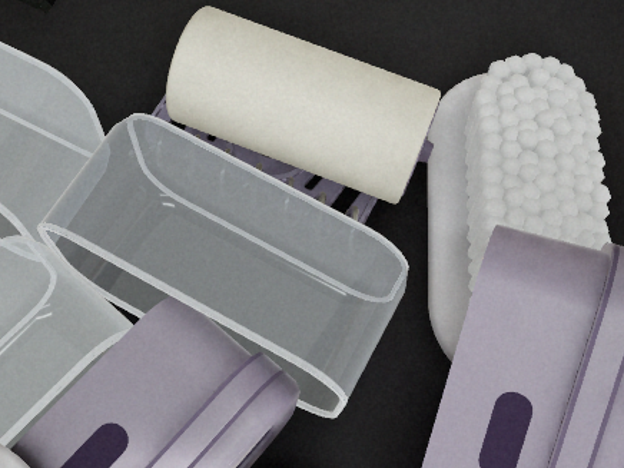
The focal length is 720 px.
The estimated depth of the purple end cap at (x=537, y=328) from the camera is 12.3 centimetres.
The depth of the surface at (x=342, y=208) is 19.4 centimetres.
The cream lint roller at (x=291, y=82) is at a depth of 16.8 centimetres.
The distance of the surface at (x=530, y=390) from the surface at (x=342, y=208) is about 8.4 centimetres.
